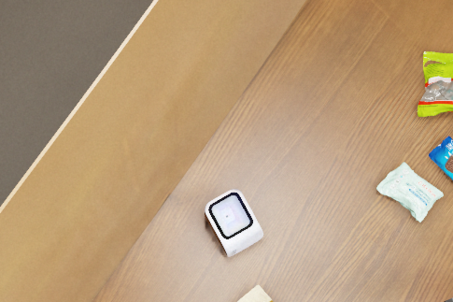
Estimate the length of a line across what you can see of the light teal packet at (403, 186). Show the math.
True span ≈ 11.6 cm
Edges: (387, 173), (430, 208)
Apparent span = sqrt((430 - 387)^2 + (208 - 173)^2) = 55 px
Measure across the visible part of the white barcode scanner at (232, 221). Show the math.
True span ≈ 9.2 cm
Edges: (213, 232), (251, 211)
Apparent span = sqrt((251 - 213)^2 + (232 - 211)^2) = 43 px
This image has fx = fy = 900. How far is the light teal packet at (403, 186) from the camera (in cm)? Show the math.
Depth = focal length * true span / apparent span = 900 * 11.6 / 55 = 189.8 cm
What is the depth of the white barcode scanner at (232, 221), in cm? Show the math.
Depth = focal length * true span / apparent span = 900 * 9.2 / 43 = 192.6 cm
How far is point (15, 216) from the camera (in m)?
1.219
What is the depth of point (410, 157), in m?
1.947
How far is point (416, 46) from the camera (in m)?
1.995
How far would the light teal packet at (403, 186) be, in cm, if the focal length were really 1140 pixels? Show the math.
Depth = focal length * true span / apparent span = 1140 * 11.6 / 55 = 240.4 cm
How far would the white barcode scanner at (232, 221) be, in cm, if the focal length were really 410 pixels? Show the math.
Depth = focal length * true span / apparent span = 410 * 9.2 / 43 = 87.7 cm
